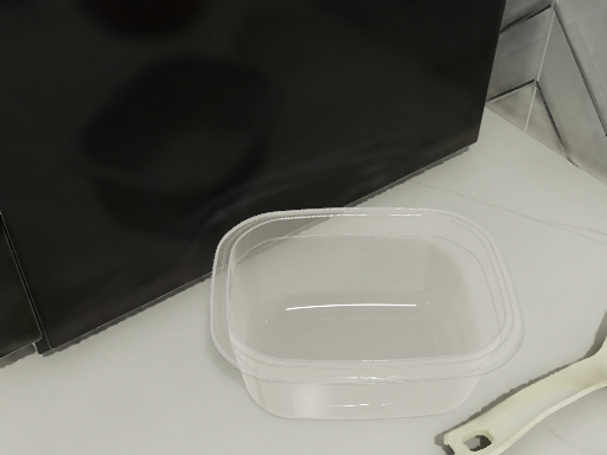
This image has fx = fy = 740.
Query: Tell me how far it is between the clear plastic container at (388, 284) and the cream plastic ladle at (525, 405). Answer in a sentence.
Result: A string stretched from the clear plastic container at (388, 284) to the cream plastic ladle at (525, 405) would measure 11.0 centimetres.
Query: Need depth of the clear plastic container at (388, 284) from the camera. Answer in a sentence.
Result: The camera is separated from the clear plastic container at (388, 284) by 44.9 centimetres.
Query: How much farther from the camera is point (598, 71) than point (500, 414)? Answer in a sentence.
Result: Compared with point (500, 414), point (598, 71) is farther from the lens by 13.4 centimetres.
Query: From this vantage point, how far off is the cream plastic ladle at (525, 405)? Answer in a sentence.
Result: The cream plastic ladle at (525, 405) sits 37.6 centimetres from the camera.
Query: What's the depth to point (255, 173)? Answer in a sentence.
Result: Point (255, 173) sits 42.9 centimetres from the camera.
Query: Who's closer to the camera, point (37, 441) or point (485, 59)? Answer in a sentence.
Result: Of point (37, 441) and point (485, 59), the one in front from the camera's view is point (37, 441).
